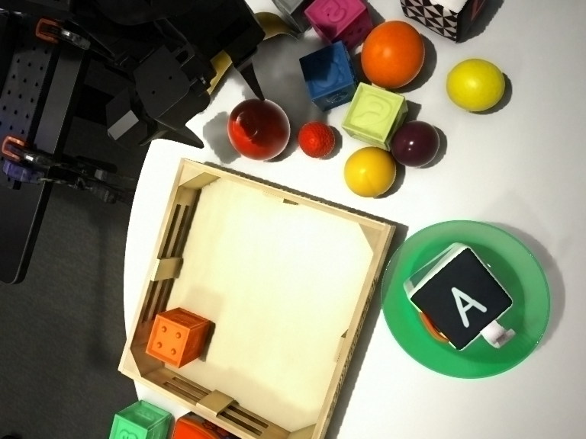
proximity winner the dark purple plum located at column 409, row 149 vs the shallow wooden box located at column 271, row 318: dark purple plum
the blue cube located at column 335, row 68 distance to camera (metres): 0.498
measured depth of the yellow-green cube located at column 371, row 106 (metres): 0.485
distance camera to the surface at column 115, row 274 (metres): 1.547
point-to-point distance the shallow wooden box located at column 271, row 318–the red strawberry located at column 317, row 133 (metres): 0.245
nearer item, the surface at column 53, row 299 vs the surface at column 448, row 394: surface at column 448, row 394
